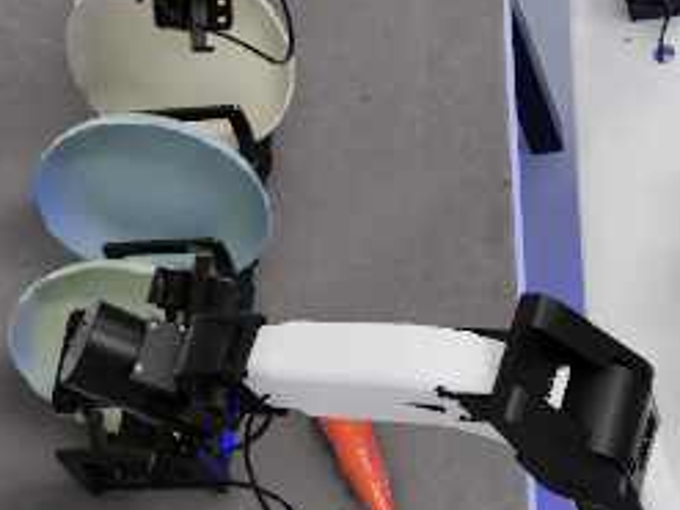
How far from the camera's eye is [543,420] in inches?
60.14

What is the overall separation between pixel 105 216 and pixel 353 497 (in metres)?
0.323

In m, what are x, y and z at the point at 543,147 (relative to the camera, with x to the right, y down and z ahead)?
(0.240, -0.127, 3.032)

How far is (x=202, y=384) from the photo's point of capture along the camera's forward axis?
5.476ft

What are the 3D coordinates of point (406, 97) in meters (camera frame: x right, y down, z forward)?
(0.057, -0.135, 2.218)

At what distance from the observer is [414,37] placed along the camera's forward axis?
7.371 ft

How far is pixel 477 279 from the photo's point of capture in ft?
6.926

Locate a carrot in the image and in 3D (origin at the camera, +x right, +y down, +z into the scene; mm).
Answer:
(353, 436), at (11, 143, 2039)

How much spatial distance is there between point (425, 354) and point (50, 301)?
54.5 centimetres

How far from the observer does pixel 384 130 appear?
220.7 centimetres

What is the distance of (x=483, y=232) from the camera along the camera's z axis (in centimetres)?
213.1

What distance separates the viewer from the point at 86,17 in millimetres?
2197

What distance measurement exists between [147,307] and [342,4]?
0.394 m

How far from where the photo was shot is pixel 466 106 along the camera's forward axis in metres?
2.197
